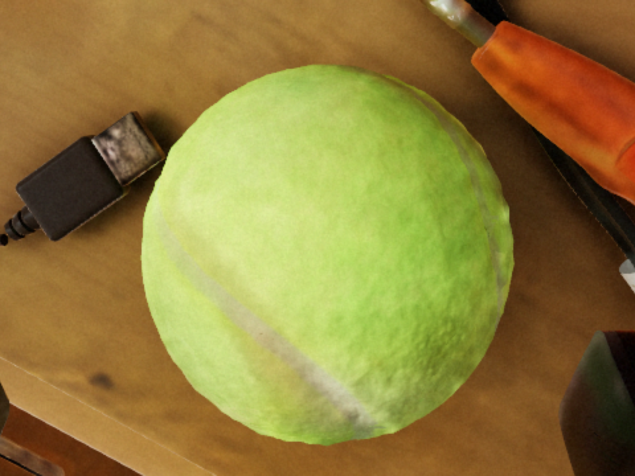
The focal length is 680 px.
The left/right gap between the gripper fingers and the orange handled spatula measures five centimetres right.
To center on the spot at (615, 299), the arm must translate right.
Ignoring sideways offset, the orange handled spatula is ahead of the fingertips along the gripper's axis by four centimetres.
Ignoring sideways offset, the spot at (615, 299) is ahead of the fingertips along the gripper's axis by three centimetres.
